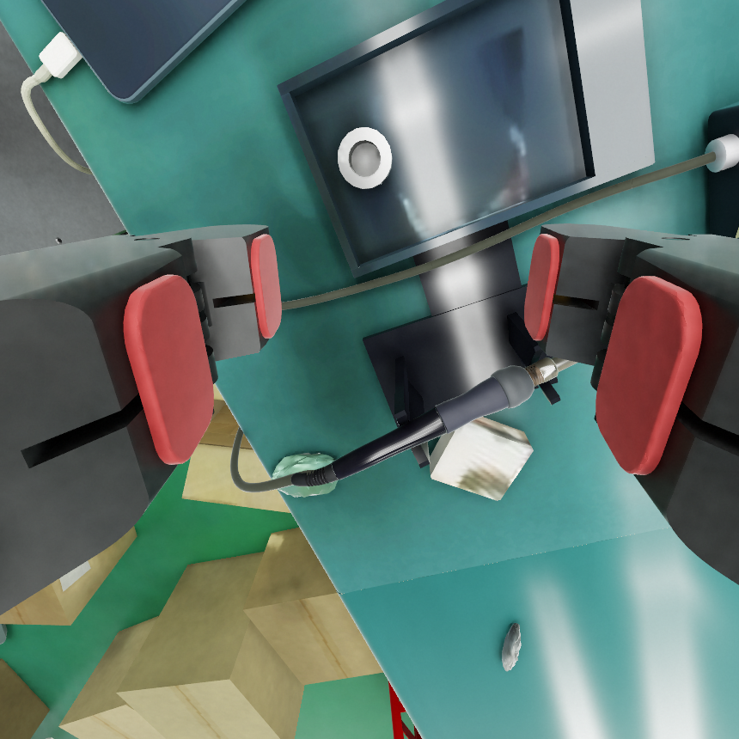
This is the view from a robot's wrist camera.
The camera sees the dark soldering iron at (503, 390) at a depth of 21.3 cm.
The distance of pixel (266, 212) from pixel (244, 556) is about 149.3 cm.
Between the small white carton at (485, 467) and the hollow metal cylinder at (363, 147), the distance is 22.8 cm.
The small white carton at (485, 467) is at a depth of 29.5 cm.
